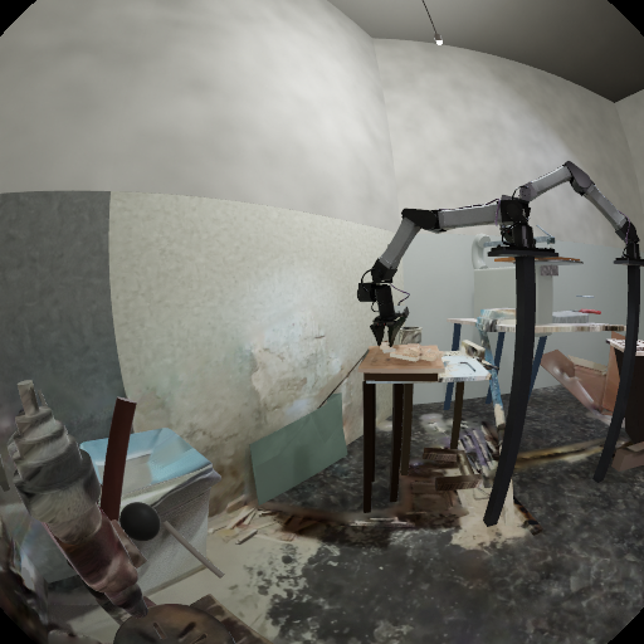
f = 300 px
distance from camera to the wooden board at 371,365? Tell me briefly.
Somewhere near 88.5 centimetres.
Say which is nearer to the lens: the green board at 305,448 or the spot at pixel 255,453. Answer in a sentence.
The closer one is the spot at pixel 255,453.
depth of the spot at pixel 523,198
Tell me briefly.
Maybe 86.5 centimetres.
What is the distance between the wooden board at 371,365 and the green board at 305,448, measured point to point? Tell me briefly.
Best guess: 60.8 centimetres.
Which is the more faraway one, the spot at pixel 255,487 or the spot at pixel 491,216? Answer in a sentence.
I think the spot at pixel 255,487.
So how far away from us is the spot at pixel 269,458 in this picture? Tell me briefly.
About 110.6 centimetres.
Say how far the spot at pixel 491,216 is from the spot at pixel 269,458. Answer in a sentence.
It comes to 116.2 centimetres.
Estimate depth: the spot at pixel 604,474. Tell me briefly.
Looks like 74.7 centimetres.
